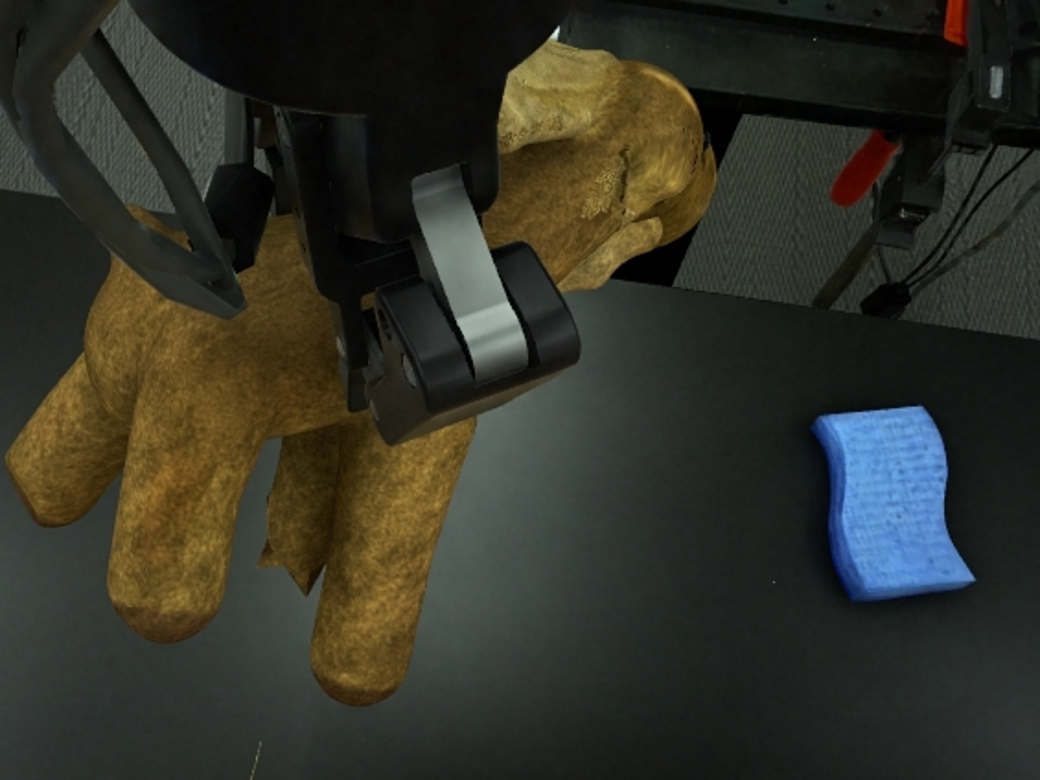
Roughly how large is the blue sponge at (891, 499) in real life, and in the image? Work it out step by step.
Actual size ~ 11.1 cm
Edges: (877, 410), (907, 595)
Apparent size = sqrt((907 - 877)**2 + (595 - 410)**2) = 187 px
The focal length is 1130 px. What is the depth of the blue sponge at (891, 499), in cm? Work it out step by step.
Depth = focal length * actual size / apparent size = 1130 * 11.1 / 187 = 67.1 cm
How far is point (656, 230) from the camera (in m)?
0.32
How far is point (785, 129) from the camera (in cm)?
165.2
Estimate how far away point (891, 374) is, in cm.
71.0
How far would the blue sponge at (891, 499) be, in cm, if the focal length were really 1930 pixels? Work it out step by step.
Depth = focal length * actual size / apparent size = 1930 * 11.1 / 187 = 114.6 cm
